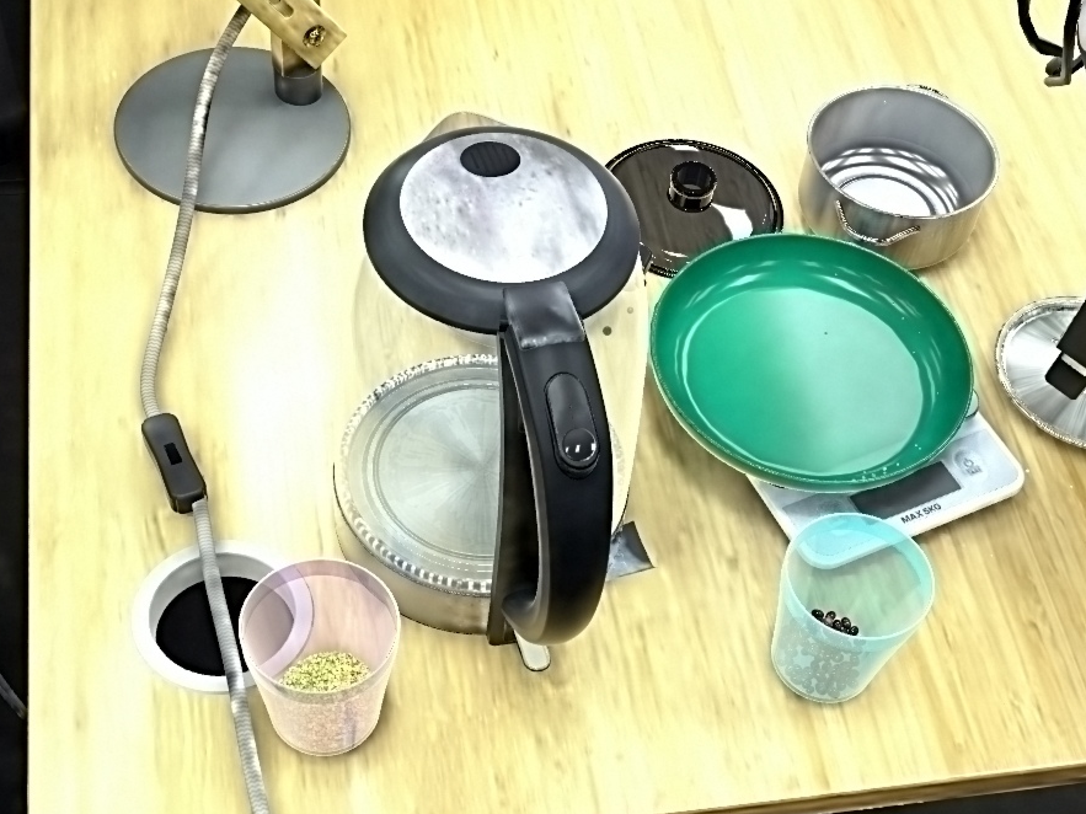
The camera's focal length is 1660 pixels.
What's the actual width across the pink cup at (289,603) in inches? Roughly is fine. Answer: about 3 inches
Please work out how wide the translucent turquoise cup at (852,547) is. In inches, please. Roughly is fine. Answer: about 4 inches
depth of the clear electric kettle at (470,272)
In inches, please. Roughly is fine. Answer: about 27 inches
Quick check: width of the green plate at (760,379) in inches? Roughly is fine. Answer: about 7 inches
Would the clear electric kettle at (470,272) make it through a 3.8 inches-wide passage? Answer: no
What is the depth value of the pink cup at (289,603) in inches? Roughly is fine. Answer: about 32 inches
